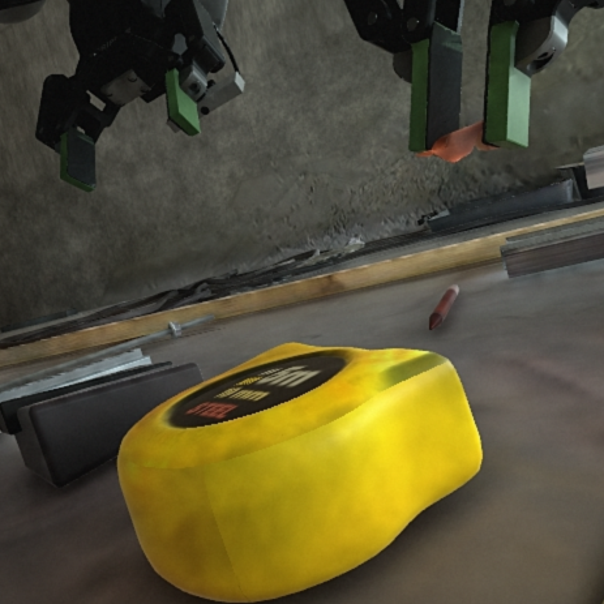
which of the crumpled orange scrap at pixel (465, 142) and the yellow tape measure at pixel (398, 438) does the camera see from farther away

The crumpled orange scrap.

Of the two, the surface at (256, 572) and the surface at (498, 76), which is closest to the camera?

The surface at (256, 572).

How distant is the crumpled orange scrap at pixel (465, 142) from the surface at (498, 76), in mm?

About 23 mm.

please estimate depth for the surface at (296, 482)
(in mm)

About 86 mm.

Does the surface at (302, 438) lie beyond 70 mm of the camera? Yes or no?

Yes.

